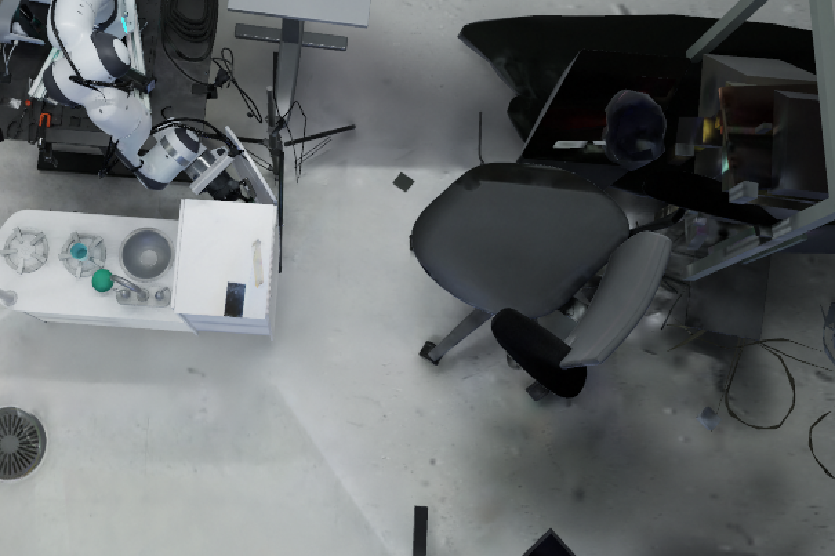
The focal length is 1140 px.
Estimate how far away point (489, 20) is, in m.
3.938
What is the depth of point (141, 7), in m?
3.296
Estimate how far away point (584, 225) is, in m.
3.427
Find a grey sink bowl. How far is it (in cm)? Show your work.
Location: (153, 244)
Edge pixels: (146, 227), (146, 282)
Size in the image = 282 - 227 = 55 px
Physical size ~ 16.4 cm
Distance = focal length * physical size / size in the image = 1140 * 16.4 / 55 = 339.9 cm
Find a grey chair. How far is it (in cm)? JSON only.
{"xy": [479, 249], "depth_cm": 339.3}
